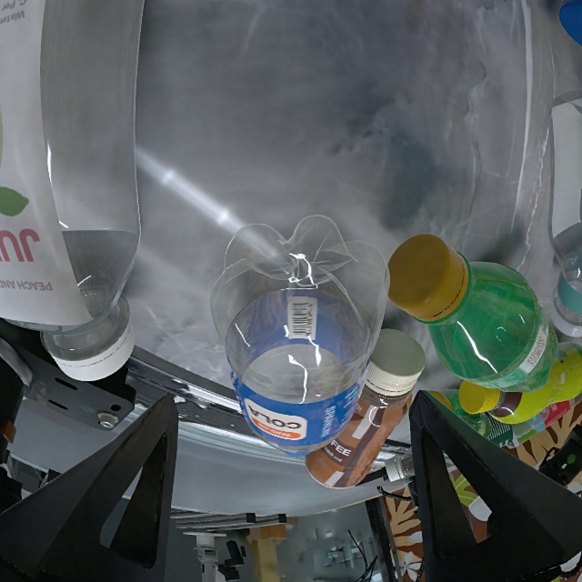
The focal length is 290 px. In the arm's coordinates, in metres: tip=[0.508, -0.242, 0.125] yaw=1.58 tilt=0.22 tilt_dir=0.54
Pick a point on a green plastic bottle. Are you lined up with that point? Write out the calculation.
Green plastic bottle: at (489, 334)
Where the gripper would land: (279, 304)
Gap right in the picture ≈ 0.078 m
Gap up in the picture ≈ 0.020 m (measured in the arm's xy plane; from this camera angle, the point appears below the landing spot)
Picture right, in the arm's axes = (cos(yaw), sin(yaw)) = (cos(1.58), sin(1.58)) = (-0.009, 1.000)
Picture up, in the arm's axes = (-sin(yaw), cos(yaw)) = (-1.000, -0.009)
Move = gap right × picture right + gap up × picture up = 0.078 × (-0.009, 1.000) + 0.020 × (-1.000, -0.009) = (-0.021, 0.078) m
New position = tip + move = (0.508, -0.242) + (-0.021, 0.078) = (0.487, -0.164) m
Length of the move = √((-0.021)² + 0.078²) = 0.081 m
Lined up (within 0.02 m)? 0.081 ≥ 0.02, so no
